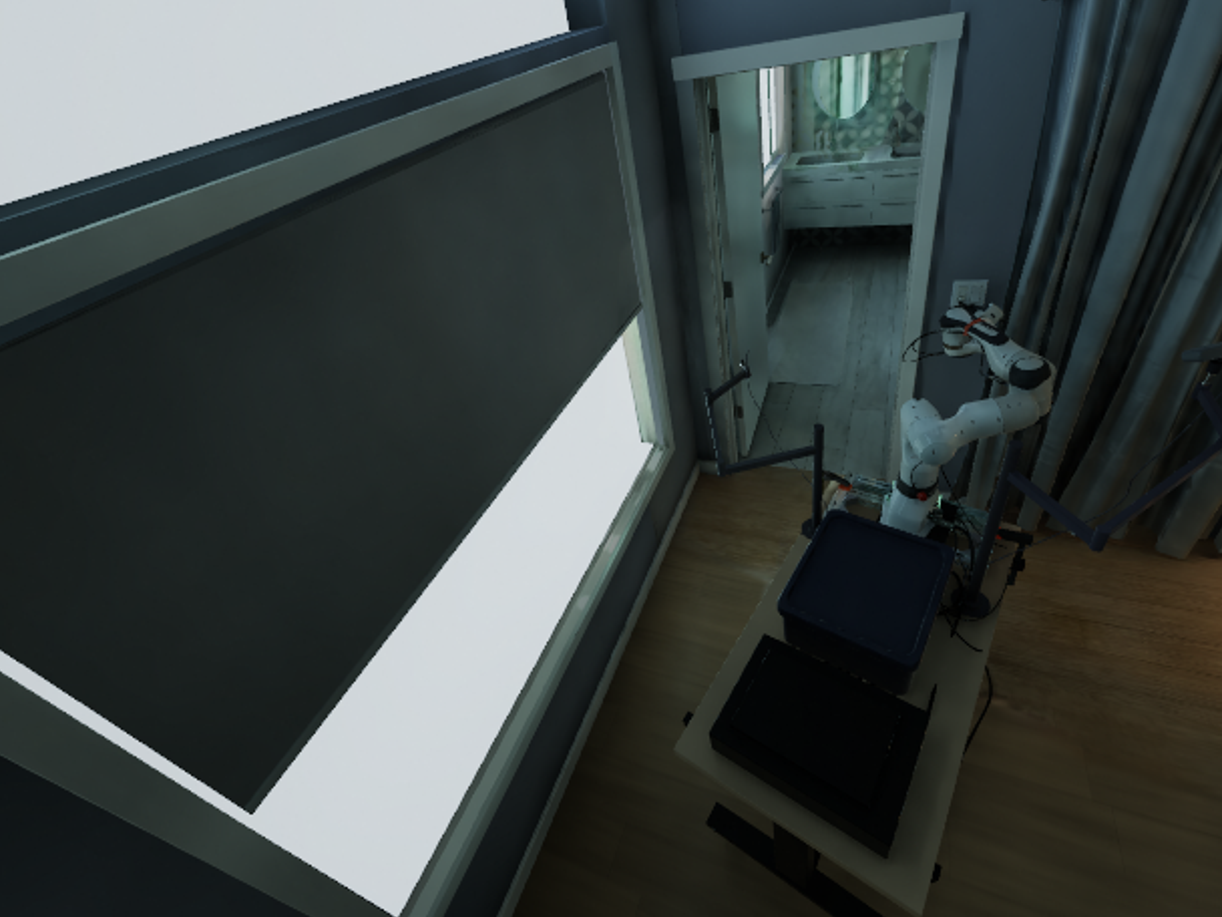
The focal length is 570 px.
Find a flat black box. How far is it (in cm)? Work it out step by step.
Location: (800, 698)
Edge pixels: (794, 802), (861, 679)
Size in pixels = sqrt((861 - 794)**2 + (802 - 679)**2) = 140 px
Real size ~ 33.5 cm
Depth = focal length * real size / size in pixels = 570 * 33.5 / 140 = 136.4 cm
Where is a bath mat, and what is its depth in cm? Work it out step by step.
Location: (800, 360)
Edge pixels: (776, 326), (847, 336)
Size in pixels = sqrt((847 - 776)**2 + (336 - 326)**2) = 72 px
Real size ~ 55.6 cm
Depth = focal length * real size / size in pixels = 570 * 55.6 / 72 = 440.2 cm
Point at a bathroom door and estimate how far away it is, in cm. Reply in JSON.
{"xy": [740, 278], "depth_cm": 290.8}
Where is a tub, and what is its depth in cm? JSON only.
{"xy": [829, 608], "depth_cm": 157.0}
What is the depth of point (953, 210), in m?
2.078
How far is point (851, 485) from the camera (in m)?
2.061
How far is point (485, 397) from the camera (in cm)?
146.4
